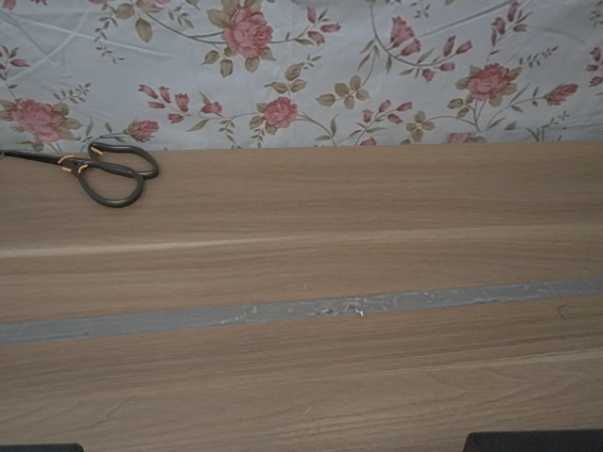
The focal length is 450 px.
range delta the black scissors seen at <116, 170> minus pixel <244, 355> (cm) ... 14
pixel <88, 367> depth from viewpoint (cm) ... 43
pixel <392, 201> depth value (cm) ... 59
